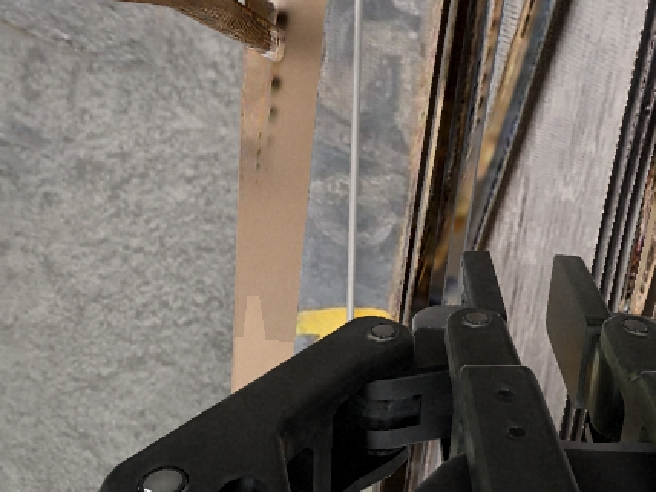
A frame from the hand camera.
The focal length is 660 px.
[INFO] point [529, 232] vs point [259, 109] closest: Point [529, 232]
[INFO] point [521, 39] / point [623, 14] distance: 0.034 meters
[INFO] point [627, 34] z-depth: 0.204 meters
